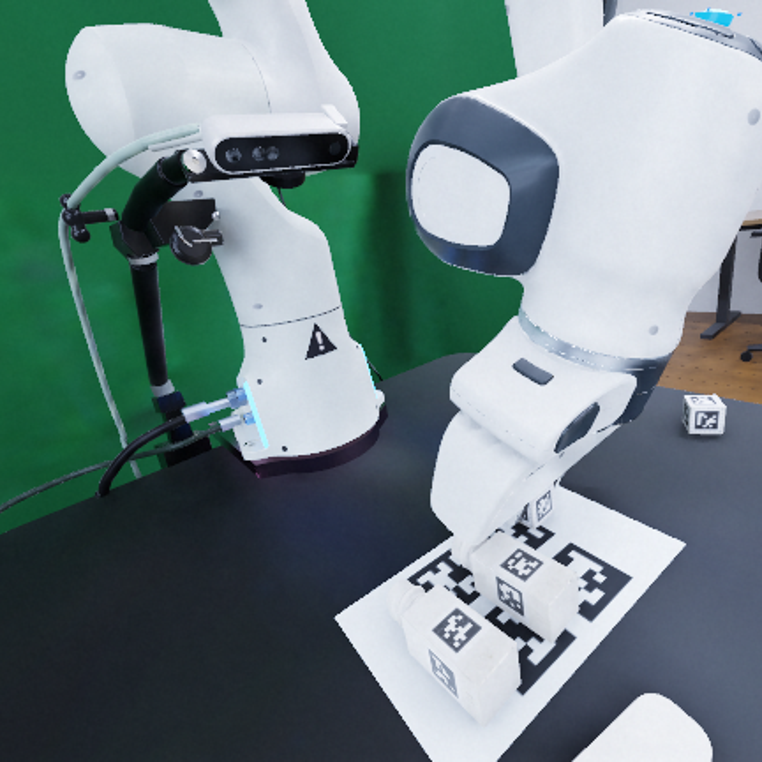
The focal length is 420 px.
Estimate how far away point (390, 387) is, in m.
0.679
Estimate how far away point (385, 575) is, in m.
0.307
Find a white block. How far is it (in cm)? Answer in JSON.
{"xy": [491, 655], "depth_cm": 20.8}
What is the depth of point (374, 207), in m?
1.081
